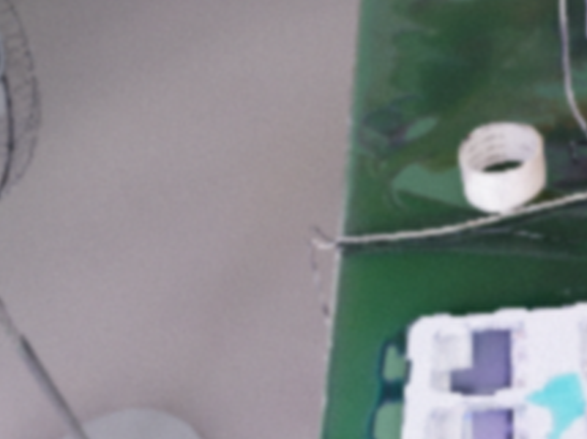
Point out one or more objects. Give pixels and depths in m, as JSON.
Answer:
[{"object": "tape roll", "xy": [500, 186], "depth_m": 1.227}]

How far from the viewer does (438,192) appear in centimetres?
130.2

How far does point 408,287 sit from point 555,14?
49.2 cm

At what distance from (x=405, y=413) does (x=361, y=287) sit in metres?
0.19

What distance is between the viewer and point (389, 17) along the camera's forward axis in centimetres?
158.9

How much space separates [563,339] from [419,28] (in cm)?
60.8

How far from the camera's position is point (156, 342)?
233.8 cm

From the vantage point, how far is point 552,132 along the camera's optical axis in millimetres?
1329

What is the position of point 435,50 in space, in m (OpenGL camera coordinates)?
(0.185, 0.219, -1.505)

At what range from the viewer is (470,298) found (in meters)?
1.17

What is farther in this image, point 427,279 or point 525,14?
point 525,14

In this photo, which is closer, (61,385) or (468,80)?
(468,80)

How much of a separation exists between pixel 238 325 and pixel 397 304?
1154 millimetres

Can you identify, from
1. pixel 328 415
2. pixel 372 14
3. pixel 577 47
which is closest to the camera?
pixel 328 415

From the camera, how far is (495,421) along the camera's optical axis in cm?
103.4

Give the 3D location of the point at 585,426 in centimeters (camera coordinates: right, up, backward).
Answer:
(26.1, -18.6, -100.0)

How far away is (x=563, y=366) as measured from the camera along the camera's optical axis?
3.459 ft

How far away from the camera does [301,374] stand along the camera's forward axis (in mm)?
2173
